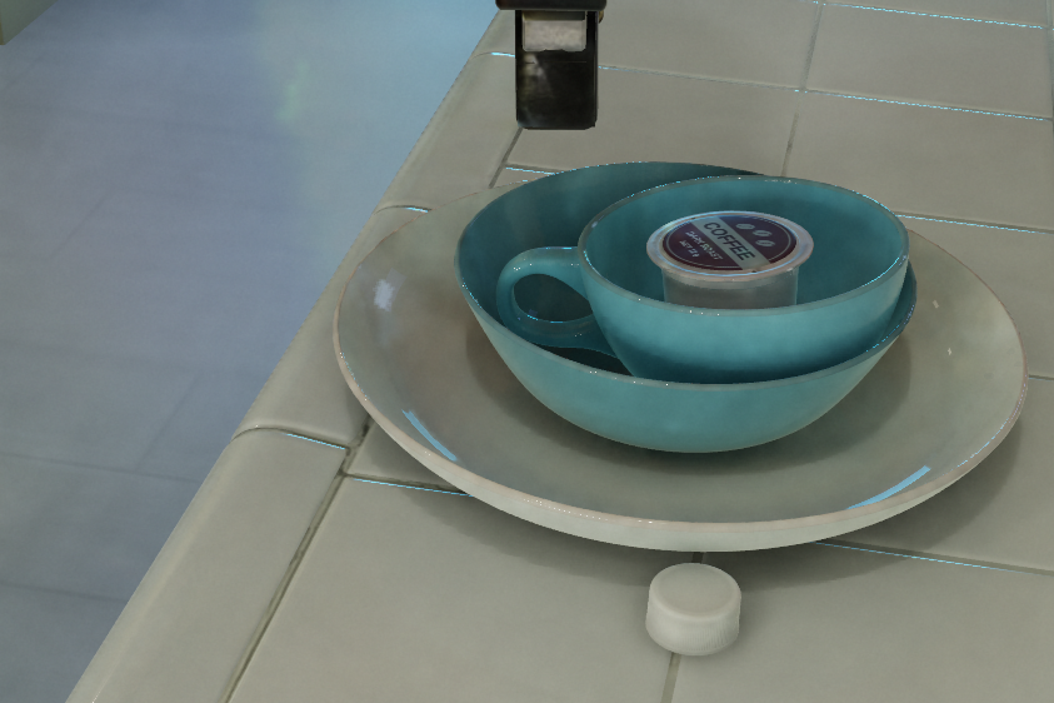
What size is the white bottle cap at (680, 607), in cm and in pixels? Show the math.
Actual span: about 2.5 cm
Opposite edges: (647, 605), (740, 612)
Apparent span = sqrt((740 - 647)^2 + (612 - 605)^2) = 93 px
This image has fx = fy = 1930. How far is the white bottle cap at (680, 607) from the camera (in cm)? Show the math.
Depth = focal length * actual span / apparent span = 1930 * 2.5 / 93 = 51.9 cm
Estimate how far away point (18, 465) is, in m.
2.140
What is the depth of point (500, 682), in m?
0.511
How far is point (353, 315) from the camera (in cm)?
61.3
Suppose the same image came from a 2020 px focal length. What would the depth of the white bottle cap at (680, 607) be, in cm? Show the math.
Depth = focal length * actual span / apparent span = 2020 * 2.5 / 93 = 54.3 cm
